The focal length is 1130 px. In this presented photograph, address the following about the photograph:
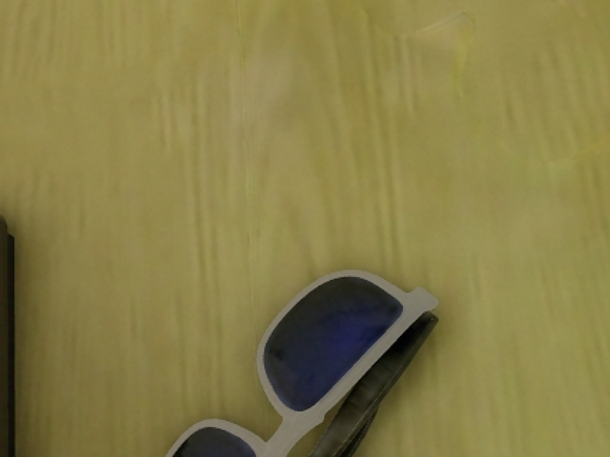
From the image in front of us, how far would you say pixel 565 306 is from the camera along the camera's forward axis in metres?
0.413

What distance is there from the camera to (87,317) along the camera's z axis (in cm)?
45.0

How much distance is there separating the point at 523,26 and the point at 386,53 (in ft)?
0.181

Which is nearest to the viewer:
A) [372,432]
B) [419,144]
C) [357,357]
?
[357,357]

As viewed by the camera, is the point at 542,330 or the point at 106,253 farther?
the point at 106,253

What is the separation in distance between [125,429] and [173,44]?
0.160 metres

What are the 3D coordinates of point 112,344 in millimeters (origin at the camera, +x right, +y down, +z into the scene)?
(-76, 46, 445)

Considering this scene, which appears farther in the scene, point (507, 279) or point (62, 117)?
point (62, 117)

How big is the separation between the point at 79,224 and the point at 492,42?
7.15 inches

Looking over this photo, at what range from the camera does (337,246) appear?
0.437m

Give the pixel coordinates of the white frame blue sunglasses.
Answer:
(303, 340)

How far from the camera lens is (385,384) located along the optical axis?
1.322 feet

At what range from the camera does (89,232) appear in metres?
0.460

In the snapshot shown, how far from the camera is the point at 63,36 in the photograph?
488 millimetres

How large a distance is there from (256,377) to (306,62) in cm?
13.0

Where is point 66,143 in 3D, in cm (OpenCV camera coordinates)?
(-10.0, -3.5, 47.3)

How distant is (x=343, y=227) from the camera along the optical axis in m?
0.438

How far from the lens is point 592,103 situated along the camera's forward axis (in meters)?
0.432
